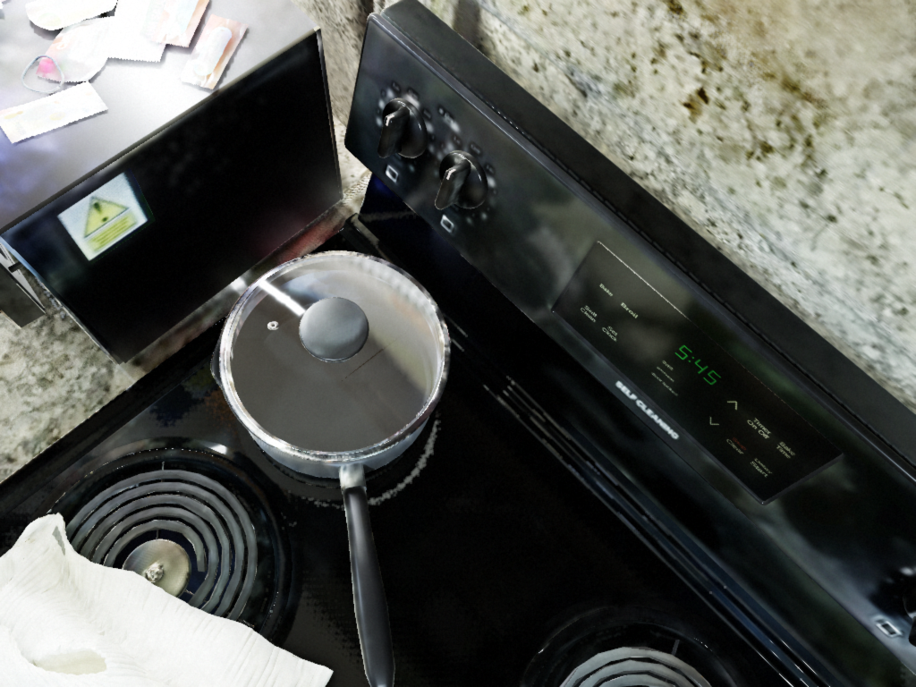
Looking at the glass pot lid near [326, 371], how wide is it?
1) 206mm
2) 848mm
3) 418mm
1
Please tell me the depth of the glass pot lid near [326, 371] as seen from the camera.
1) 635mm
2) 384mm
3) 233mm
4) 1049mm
1
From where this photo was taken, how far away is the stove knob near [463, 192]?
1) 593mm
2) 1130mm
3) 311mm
1
